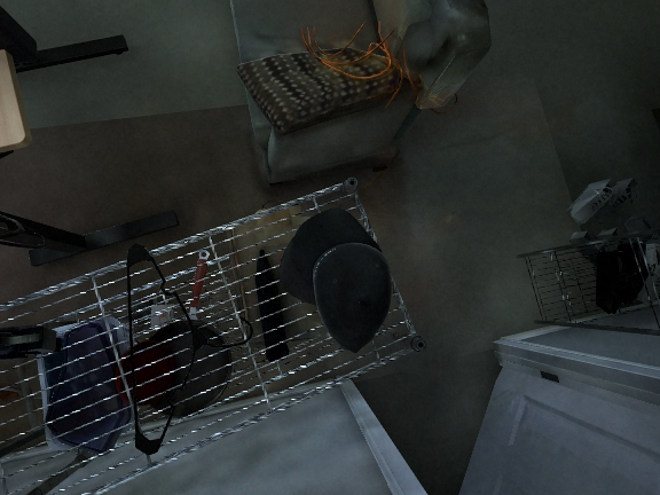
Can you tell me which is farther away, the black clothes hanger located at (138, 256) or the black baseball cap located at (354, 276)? black clothes hanger
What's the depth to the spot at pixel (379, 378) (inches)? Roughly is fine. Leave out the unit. 64
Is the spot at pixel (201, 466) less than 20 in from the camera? No.
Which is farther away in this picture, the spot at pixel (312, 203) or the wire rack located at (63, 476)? spot at pixel (312, 203)
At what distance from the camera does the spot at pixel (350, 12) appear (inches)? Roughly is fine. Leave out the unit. 55
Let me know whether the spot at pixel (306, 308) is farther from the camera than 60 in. No.
